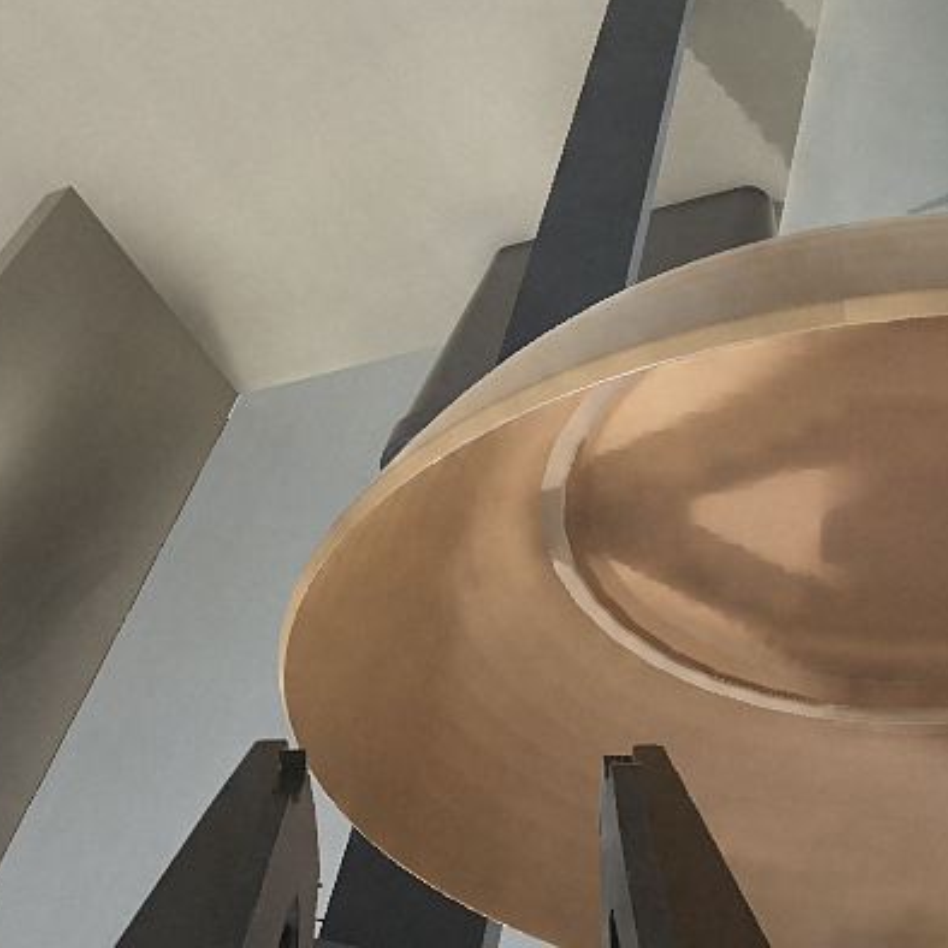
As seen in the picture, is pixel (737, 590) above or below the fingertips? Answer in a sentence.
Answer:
In the picture, pixel (737, 590) is above the fingertips.
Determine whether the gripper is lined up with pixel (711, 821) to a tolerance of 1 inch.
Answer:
no
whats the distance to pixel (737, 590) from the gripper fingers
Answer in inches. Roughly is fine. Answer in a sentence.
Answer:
From the end effector fingertips to pixel (737, 590) it is 2 inches.
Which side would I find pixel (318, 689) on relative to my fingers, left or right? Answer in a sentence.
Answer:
The lateral correction needed for pixel (318, 689) is to the left.
